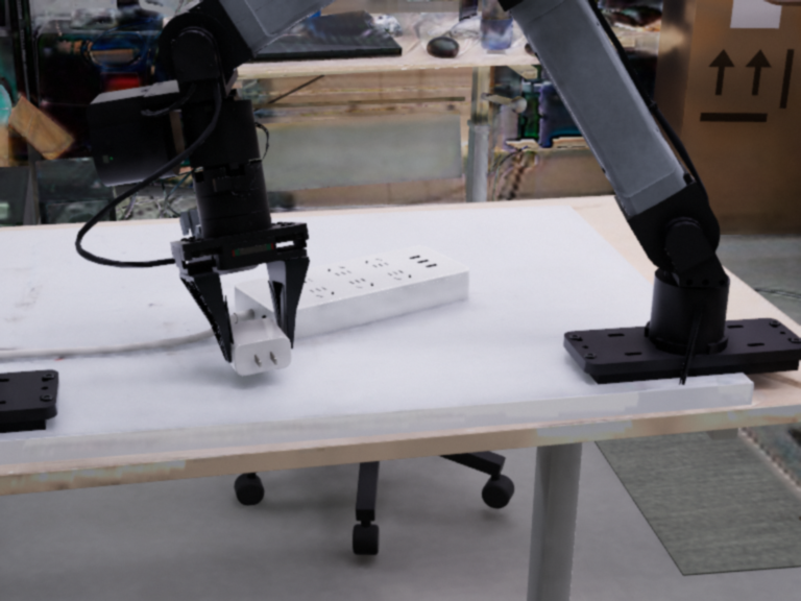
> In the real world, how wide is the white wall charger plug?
I'd estimate 4.8 cm.
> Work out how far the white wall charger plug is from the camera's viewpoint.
Approximately 104.0 cm.
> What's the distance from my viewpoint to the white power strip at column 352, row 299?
Roughly 116.3 cm.
